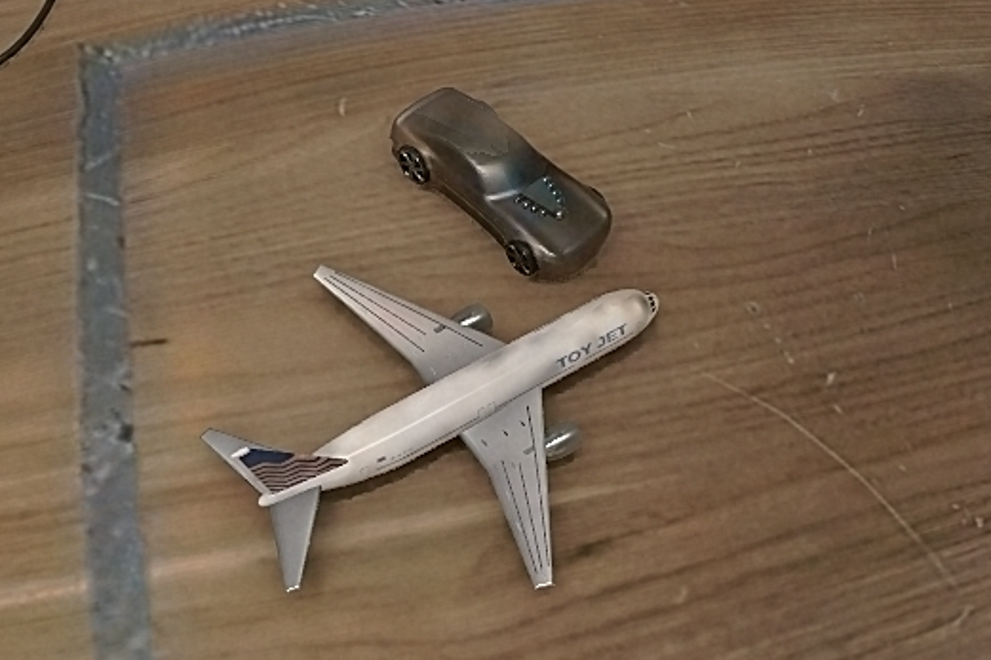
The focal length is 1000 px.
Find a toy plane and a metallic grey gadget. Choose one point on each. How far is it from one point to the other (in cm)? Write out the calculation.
Toy plane: pixel (491, 402), depth ≈ 30.2 cm
Metallic grey gadget: pixel (525, 202), depth ≈ 34.1 cm
Offset in the image plane ≈ 7.3 cm
Depth offset = 34.1 - 30.2 = 3.9 cm
Distance = √(offset in the image plane² + depth offset²) = √(7.3² + 3.9²) = 8.3 cm
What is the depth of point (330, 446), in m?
0.294
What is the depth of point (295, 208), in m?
0.365
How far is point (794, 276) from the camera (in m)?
0.347
